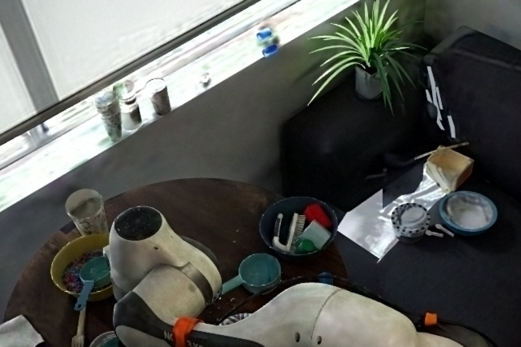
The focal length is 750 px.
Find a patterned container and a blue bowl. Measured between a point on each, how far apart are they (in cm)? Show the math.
Patterned container: at (402, 219), depth ≈ 267.2 cm
Blue bowl: at (480, 213), depth ≈ 266.8 cm
Gap across the image ≈ 27.5 cm
Depth gap = 267.2 − 266.8 = 0.4 cm
Straight-line distance = √(gap across the image² + depth gap²) = √(27.5² + 0.4²) = 27.5 cm
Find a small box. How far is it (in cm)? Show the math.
Position in the image: (454, 163)
Edges: (434, 181), (461, 154)
Size in the image = √((461 − 434)² + (181 − 154)²) = 38 px
Real size ≈ 14.0 cm
Distance = focal length × real size / size in the image = 750 × 14.0 / 38 = 276.3 cm
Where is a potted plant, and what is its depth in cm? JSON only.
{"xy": [366, 85], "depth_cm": 273.4}
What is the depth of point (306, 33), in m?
2.617
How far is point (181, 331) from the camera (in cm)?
99.9
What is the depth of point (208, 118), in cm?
252.6
